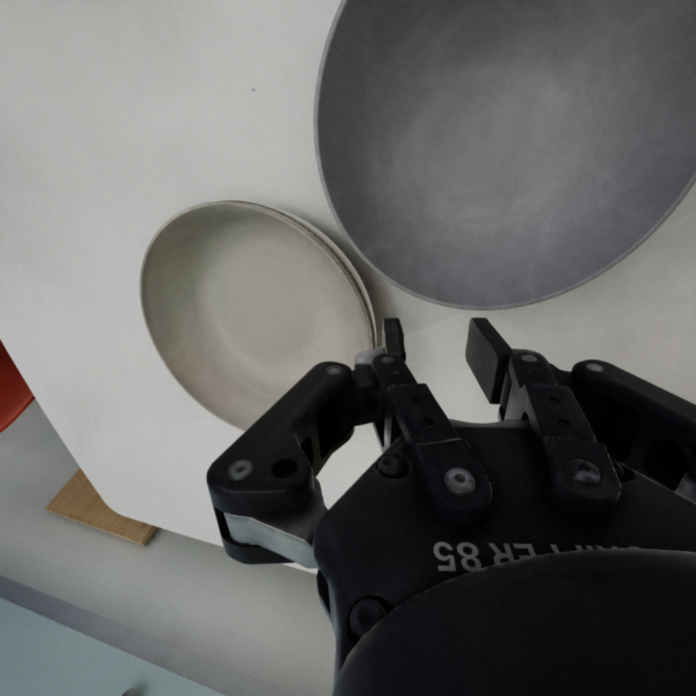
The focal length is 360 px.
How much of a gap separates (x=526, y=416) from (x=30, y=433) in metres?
1.320

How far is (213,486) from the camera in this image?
80 mm

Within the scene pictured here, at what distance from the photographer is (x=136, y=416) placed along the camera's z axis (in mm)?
510

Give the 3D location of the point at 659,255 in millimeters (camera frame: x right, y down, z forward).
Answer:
(207, -62, 242)

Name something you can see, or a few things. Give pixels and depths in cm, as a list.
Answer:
- beige dish [344,264]: 25.9 cm

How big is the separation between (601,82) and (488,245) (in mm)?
95

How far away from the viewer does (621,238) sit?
0.577ft

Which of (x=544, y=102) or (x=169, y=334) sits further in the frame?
(x=169, y=334)

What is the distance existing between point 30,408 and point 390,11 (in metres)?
1.416

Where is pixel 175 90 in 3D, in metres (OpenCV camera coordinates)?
(-0.136, -0.203, 0.287)

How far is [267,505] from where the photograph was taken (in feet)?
0.262

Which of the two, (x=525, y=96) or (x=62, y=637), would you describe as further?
(x=62, y=637)

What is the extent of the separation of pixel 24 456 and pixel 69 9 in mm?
1041

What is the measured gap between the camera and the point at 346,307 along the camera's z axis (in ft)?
1.028

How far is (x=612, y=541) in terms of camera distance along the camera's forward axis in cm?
6.8

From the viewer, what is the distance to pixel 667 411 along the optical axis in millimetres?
97

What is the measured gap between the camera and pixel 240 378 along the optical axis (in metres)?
0.389

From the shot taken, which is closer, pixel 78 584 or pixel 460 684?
pixel 460 684
